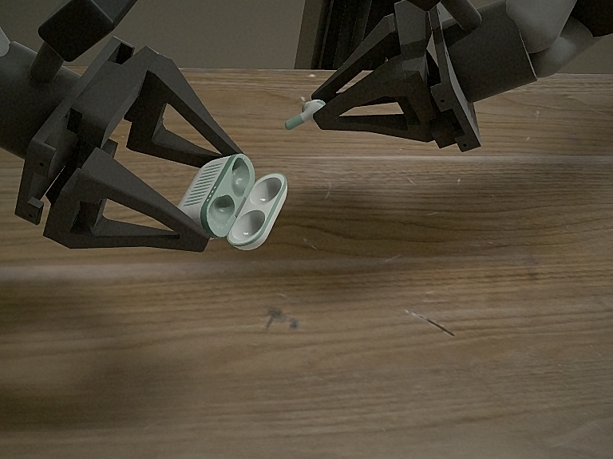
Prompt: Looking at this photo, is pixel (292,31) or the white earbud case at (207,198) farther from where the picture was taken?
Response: The farther one is pixel (292,31).

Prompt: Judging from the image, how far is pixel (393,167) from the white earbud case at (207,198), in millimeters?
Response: The distance is about 287 mm.

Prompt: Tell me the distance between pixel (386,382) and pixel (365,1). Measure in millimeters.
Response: It comes to 657 mm.

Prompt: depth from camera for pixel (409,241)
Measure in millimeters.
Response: It's roughly 734 mm from the lens.

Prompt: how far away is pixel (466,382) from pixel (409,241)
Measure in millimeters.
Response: I get 126 mm.

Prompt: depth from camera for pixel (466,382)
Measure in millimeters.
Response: 657 mm from the camera.

